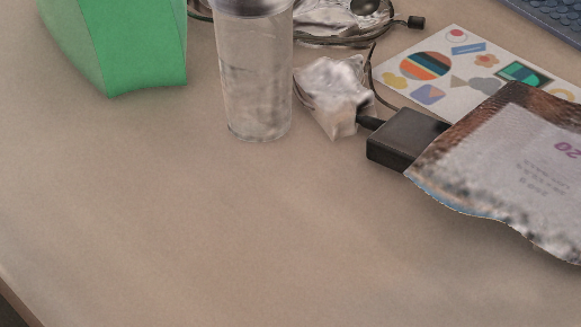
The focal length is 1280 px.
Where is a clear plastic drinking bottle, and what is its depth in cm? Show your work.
Position in the image: (246, 102)
Opposite edges: (220, 75), (292, 72)
Size in pixels = sqrt((292 - 220)^2 + (75 - 72)^2) = 72 px
Real size ≈ 7.6 cm
Depth = focal length * real size / size in pixels = 1280 * 7.6 / 72 = 135.1 cm
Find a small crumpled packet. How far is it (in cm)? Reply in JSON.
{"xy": [349, 96], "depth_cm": 141.2}
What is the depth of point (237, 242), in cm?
126.4
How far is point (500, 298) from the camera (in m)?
1.200
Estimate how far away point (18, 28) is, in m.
1.576
